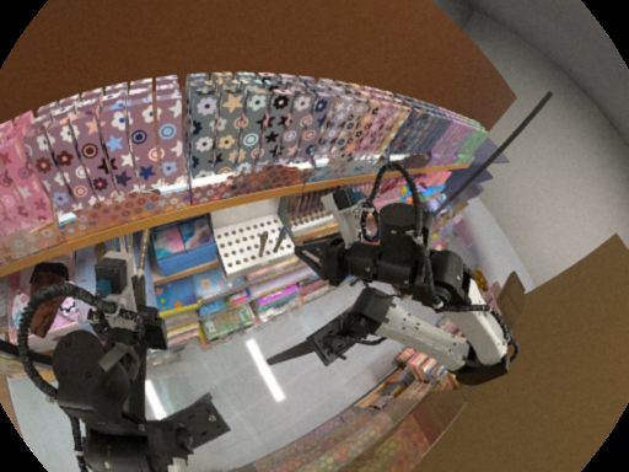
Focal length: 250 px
Question: Can you tell how far the surface at (59, 197) is from the camera?
(A) 41.1cm
(B) 87.2cm
(C) 185.0cm
(D) 19.4cm
Answer: D

Question: I need the actual distance from the slim floral carton near (343, 110) to the slim dark grey carton near (246, 148), not the on-screen one.
(A) 16.9cm
(B) 7.8cm
Answer: A

Question: Need to know the nearer one: the surface at (86, 204) or the slim floral carton near (343, 110).
(A) the surface at (86, 204)
(B) the slim floral carton near (343, 110)
Answer: A

